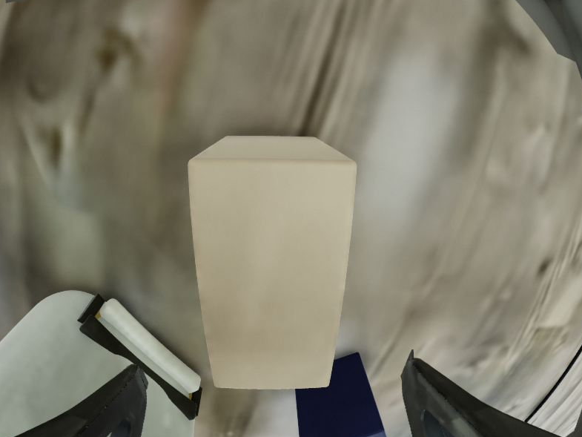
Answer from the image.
Q1. Can you tell if the tan box at <306, 190> is more than 0.2 metres away from the camera? True or false?
A1. false

Q2. In three-dimensional space, how far apart are the tan box at <306, 190> and the point at <357, 314>? Use m.
A2. About 0.166 metres, straight-line.

Q3. The navy box at <329, 419> is how far from the camera? Use m.
A3. Its depth is about 0.193 metres.

